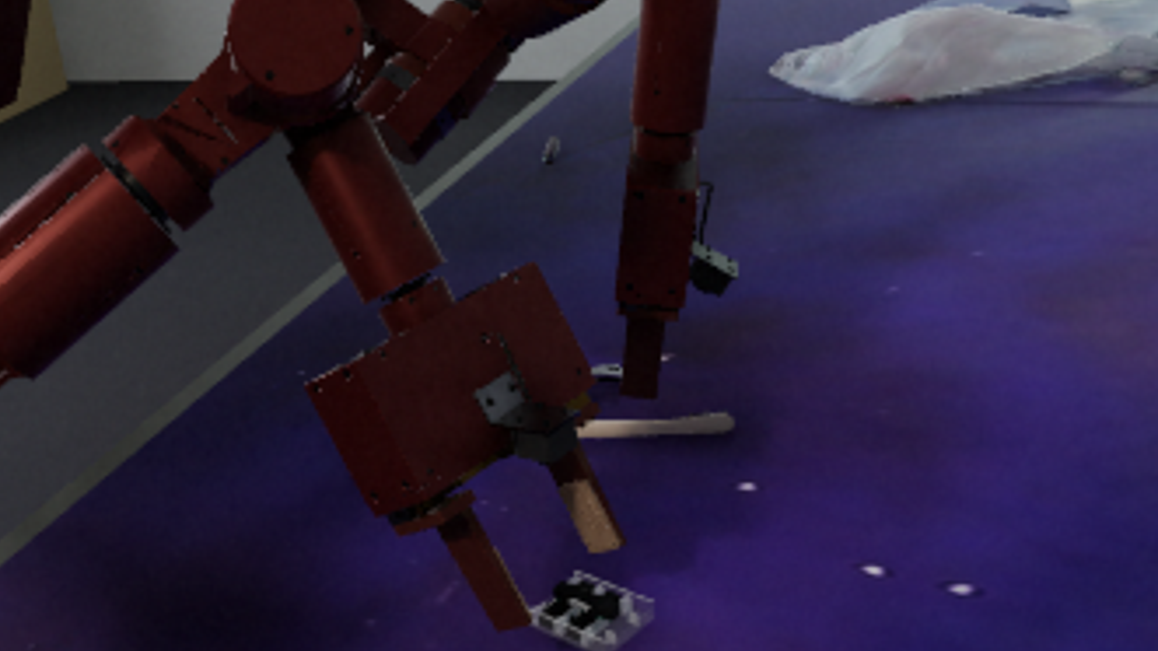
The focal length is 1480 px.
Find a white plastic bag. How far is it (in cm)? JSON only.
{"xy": [946, 68], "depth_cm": 156.4}
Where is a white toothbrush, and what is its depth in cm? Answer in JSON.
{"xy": [711, 425], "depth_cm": 95.4}
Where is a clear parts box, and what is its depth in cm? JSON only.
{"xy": [596, 635], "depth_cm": 77.4}
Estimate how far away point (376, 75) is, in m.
1.104
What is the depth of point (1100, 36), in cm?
156.2
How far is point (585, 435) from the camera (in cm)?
96.5
